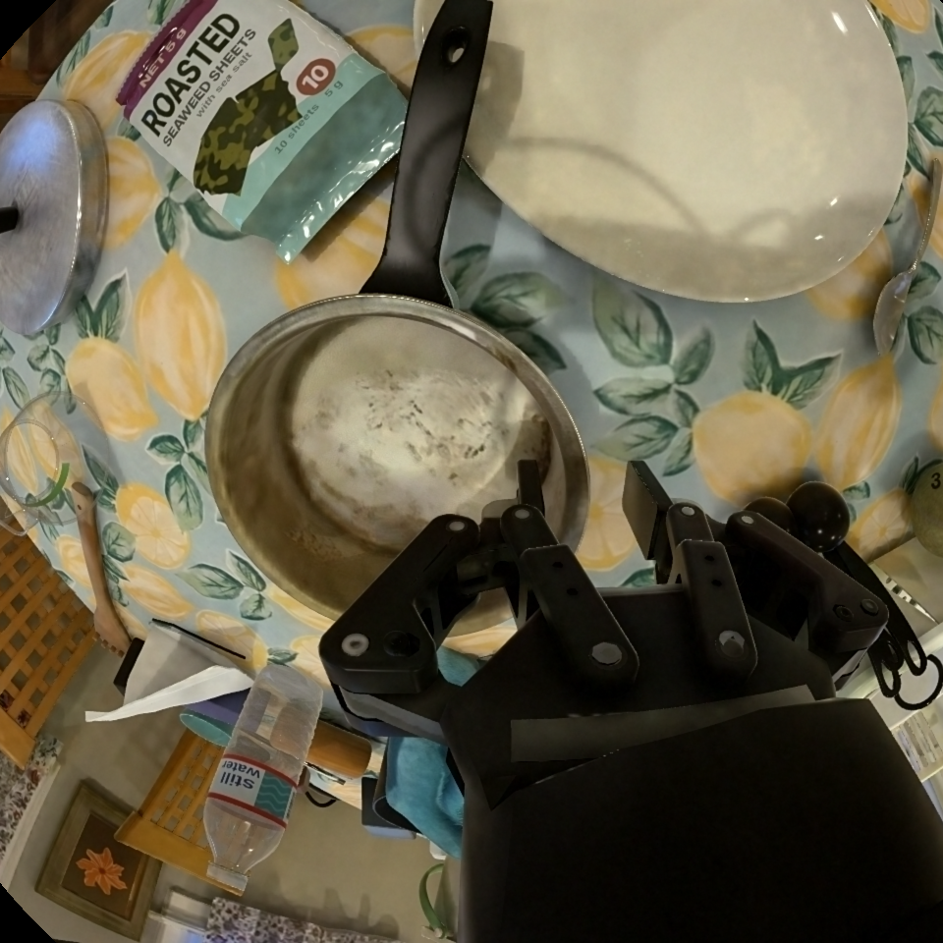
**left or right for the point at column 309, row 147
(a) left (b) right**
a

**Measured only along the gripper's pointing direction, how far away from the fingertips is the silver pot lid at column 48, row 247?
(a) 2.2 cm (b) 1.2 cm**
a

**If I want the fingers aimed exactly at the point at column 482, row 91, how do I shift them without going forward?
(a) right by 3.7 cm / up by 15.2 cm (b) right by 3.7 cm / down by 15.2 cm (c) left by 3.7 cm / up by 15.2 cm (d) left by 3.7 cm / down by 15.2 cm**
c

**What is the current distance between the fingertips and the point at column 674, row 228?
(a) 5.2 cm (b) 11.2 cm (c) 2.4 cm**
b

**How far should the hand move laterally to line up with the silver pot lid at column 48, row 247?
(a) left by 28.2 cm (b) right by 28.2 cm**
a

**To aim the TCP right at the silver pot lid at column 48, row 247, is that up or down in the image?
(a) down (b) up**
b

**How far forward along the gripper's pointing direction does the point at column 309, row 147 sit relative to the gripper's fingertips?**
0.5 cm

